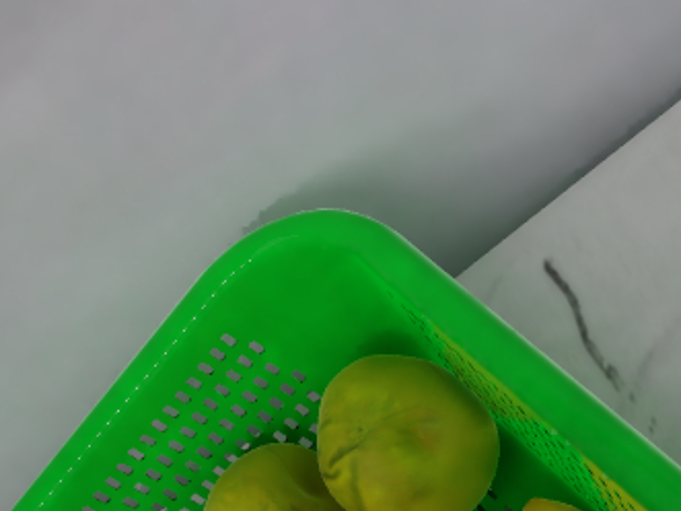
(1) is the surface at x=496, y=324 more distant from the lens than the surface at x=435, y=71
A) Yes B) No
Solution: B)
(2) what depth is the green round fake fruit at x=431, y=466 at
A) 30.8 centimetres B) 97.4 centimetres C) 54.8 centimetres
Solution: C)
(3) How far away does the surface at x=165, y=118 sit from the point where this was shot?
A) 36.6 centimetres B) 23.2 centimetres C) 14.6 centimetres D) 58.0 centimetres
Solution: D)
